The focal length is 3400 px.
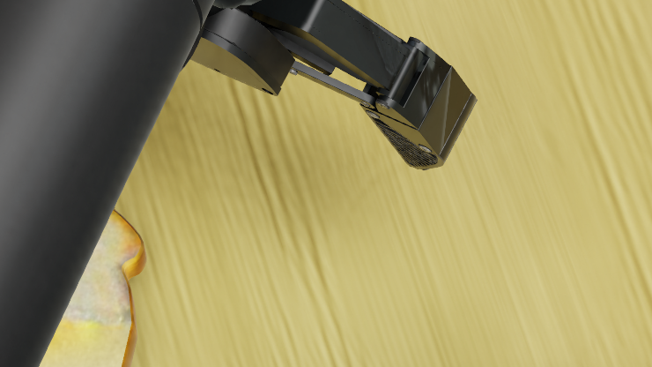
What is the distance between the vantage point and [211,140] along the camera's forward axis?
141.3 cm

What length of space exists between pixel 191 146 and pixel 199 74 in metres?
0.03

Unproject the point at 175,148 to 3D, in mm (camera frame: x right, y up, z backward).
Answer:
(-62, 14, -1412)

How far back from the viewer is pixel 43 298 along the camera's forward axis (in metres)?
0.88

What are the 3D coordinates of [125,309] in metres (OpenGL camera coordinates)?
(-0.079, -0.050, -1.346)

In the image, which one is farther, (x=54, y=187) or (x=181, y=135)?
(x=181, y=135)

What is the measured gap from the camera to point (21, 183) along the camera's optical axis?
87.4 centimetres

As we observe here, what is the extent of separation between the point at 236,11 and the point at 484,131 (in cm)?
31.4

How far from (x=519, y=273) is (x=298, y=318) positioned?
0.09m

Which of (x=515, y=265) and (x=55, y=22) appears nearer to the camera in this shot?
(x=55, y=22)

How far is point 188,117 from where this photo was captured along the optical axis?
1419 millimetres

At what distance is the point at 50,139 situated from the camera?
2.888 ft

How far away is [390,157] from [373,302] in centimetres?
6.6

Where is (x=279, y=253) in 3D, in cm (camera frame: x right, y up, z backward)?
(-1.9, -2.9, -138.7)

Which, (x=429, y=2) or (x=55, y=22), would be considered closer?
(x=55, y=22)

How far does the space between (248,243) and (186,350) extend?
5.4cm

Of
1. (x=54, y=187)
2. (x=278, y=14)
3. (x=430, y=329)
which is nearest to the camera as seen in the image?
(x=54, y=187)

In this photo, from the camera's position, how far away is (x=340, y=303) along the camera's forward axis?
1376 millimetres

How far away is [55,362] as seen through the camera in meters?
1.34

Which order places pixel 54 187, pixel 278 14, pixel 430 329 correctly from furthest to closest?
pixel 430 329 → pixel 278 14 → pixel 54 187

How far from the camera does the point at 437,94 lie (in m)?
1.16

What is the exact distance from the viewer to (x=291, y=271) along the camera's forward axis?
1383 mm

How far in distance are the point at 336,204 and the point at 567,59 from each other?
11.7 cm
